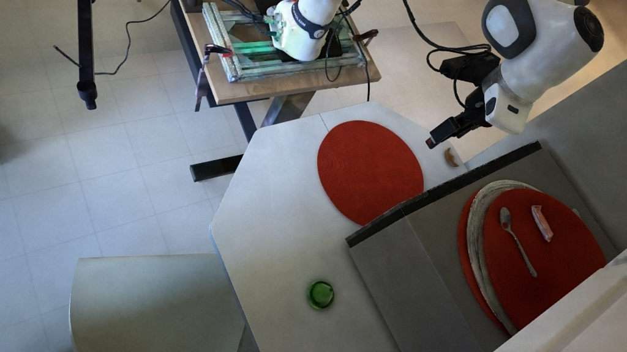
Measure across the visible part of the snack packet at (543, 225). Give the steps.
Real span ~ 9.0 cm
Edge pixels: (535, 205), (549, 241)
Span in the image = sqrt((549 - 535)**2 + (241 - 205)**2) = 39 px
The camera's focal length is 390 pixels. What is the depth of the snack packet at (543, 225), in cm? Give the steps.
Distance from the camera = focal length * real span / span in the image = 390 * 9.0 / 39 = 90.0 cm
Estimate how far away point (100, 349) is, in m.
1.014
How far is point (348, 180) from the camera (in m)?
1.169
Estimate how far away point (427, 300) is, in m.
0.840
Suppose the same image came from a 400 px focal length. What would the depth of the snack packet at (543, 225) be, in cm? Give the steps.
Distance from the camera = focal length * real span / span in the image = 400 * 9.0 / 39 = 92.3 cm
